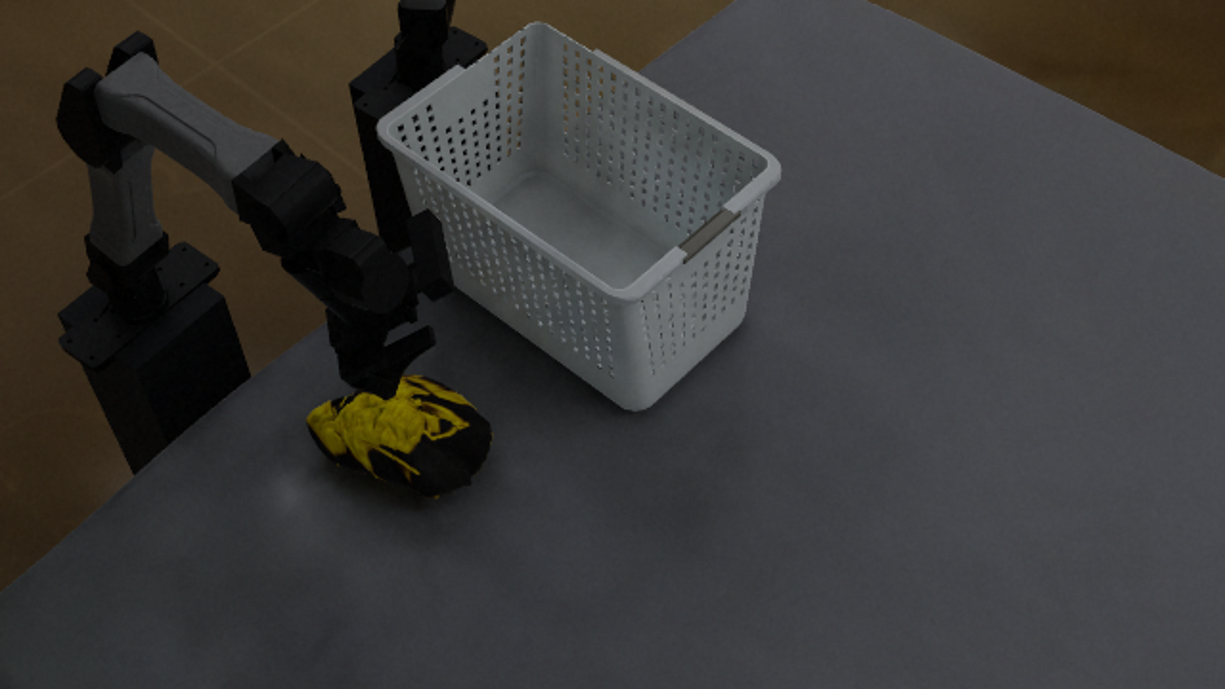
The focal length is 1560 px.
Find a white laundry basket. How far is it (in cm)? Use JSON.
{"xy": [571, 265], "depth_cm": 156.7}
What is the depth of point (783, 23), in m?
2.148
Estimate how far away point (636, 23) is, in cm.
300.1
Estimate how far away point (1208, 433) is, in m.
1.717
